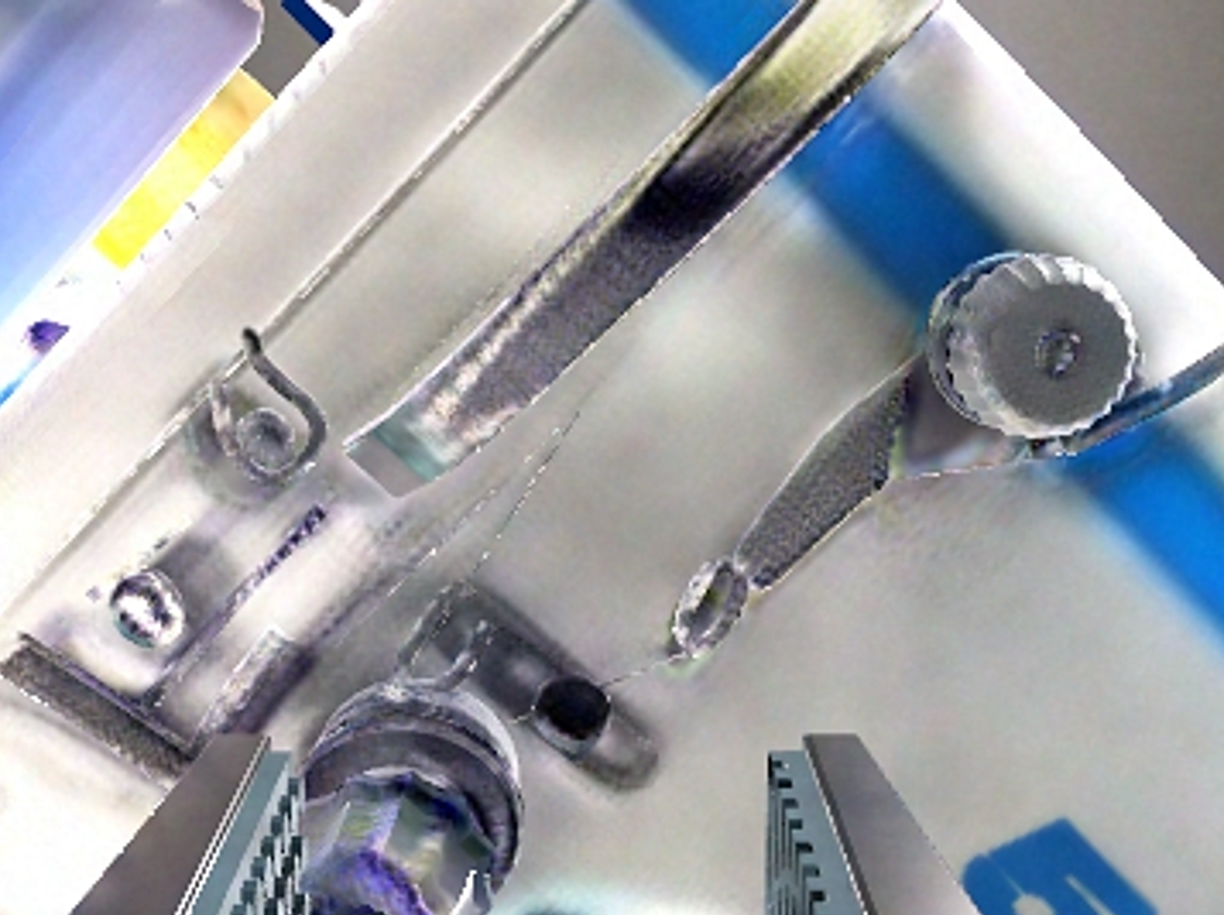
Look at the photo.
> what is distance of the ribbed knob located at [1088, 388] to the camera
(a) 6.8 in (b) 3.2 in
(a)
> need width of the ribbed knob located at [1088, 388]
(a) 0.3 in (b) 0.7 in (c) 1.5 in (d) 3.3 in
(b)
